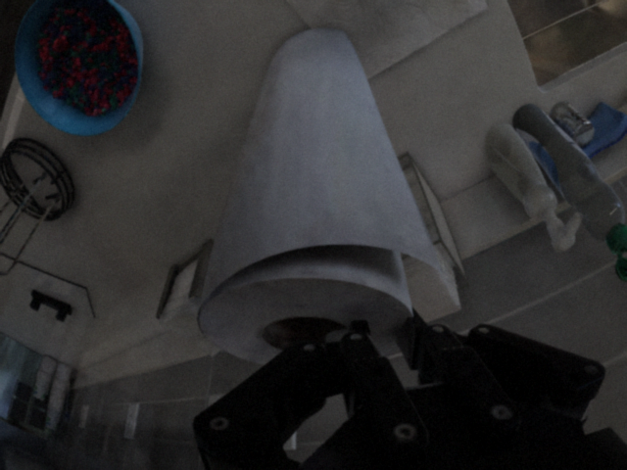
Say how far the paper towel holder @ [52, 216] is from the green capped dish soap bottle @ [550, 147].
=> 74.9 centimetres
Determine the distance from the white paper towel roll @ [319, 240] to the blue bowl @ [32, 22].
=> 38.8 centimetres
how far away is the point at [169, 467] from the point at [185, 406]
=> 15.3 centimetres
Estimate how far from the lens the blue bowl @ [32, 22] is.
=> 19.6 centimetres
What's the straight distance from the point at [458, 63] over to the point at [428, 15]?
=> 6.8 centimetres
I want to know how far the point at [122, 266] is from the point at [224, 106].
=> 44.0 centimetres
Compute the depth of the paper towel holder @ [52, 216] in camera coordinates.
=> 44.4 centimetres
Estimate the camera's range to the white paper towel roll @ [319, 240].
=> 11.0 centimetres
